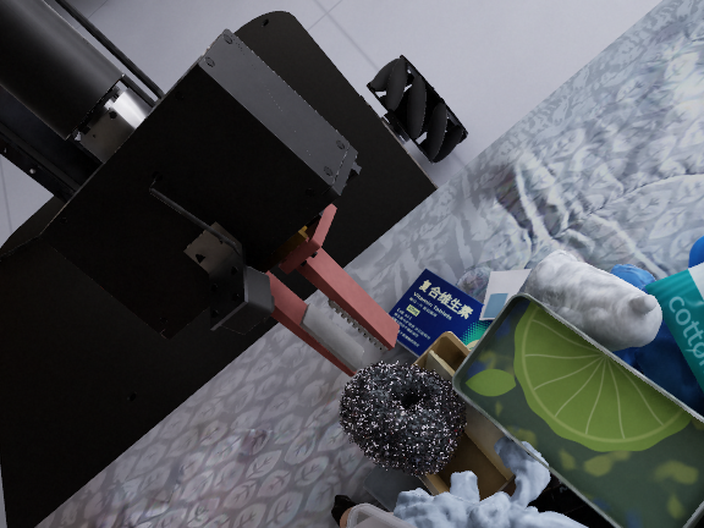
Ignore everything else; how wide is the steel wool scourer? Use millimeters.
approximately 70 millimetres
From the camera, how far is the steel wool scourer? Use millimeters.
approximately 536 millimetres
